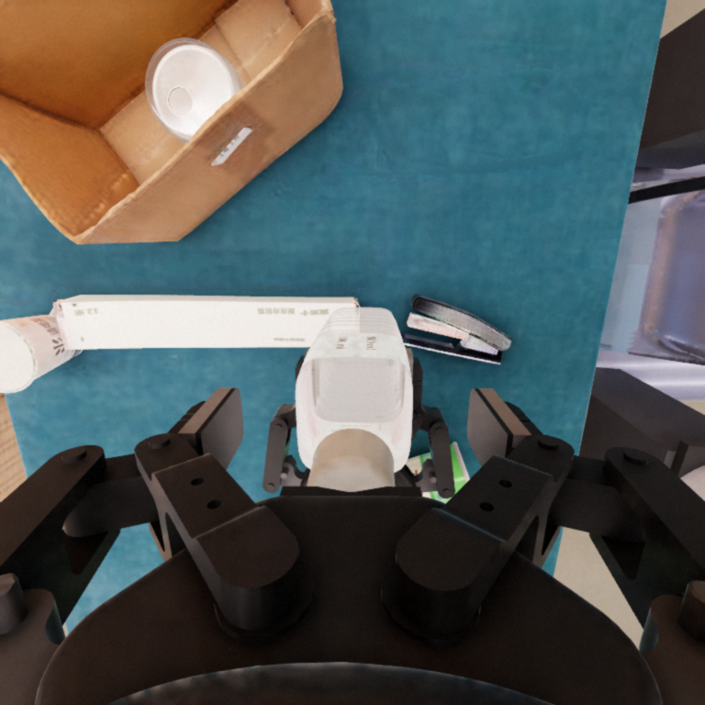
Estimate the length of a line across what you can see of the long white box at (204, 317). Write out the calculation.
Real span ≈ 5.6 cm
Edges: (204, 295), (204, 347)
Apparent span = 347 - 295 = 52 px
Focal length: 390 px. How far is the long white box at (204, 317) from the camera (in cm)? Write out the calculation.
Depth = focal length * real span / apparent span = 390 * 5.6 / 52 = 42.0 cm
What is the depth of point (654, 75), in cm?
54.0
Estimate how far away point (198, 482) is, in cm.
8.1
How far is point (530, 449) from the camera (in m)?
0.099
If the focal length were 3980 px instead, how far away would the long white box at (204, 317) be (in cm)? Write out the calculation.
Depth = focal length * real span / apparent span = 3980 * 5.6 / 52 = 428.6 cm
